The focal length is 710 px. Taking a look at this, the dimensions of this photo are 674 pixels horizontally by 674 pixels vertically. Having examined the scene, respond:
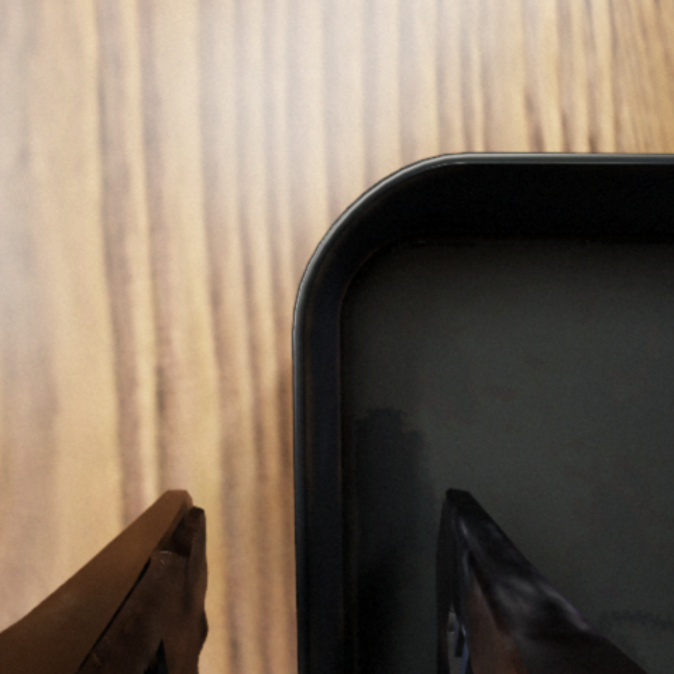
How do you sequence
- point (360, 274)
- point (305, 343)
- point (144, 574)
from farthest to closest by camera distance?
1. point (360, 274)
2. point (305, 343)
3. point (144, 574)

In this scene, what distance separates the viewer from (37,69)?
13.1 cm

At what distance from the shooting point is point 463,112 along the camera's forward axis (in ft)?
0.45

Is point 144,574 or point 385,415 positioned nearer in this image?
point 144,574

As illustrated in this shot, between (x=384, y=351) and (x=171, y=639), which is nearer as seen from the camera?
(x=171, y=639)

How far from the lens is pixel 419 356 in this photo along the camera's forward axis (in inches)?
4.93

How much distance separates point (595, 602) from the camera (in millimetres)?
129

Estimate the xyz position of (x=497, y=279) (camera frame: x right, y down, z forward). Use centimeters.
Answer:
(2.9, -1.0, 12.6)

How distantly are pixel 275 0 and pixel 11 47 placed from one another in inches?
1.95

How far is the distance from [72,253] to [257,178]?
0.04m

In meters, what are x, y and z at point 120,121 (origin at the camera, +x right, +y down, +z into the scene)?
(-0.040, -0.040, 0.133)

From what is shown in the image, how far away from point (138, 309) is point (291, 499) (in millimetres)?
47

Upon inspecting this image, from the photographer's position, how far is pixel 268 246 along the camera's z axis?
13.5 centimetres

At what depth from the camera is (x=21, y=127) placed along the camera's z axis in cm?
13.2

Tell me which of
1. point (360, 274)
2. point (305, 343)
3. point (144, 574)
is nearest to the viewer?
point (144, 574)

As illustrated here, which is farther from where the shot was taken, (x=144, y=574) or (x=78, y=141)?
(x=78, y=141)

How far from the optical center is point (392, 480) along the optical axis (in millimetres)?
126

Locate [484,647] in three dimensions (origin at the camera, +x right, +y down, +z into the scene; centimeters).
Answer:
(1.4, 2.9, 6.6)

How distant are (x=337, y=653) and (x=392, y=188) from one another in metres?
0.08

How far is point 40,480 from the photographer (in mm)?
134

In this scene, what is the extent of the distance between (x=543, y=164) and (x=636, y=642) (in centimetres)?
9.1

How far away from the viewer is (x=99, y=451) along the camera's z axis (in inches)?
5.31

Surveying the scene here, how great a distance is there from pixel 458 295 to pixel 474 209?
0.064ft
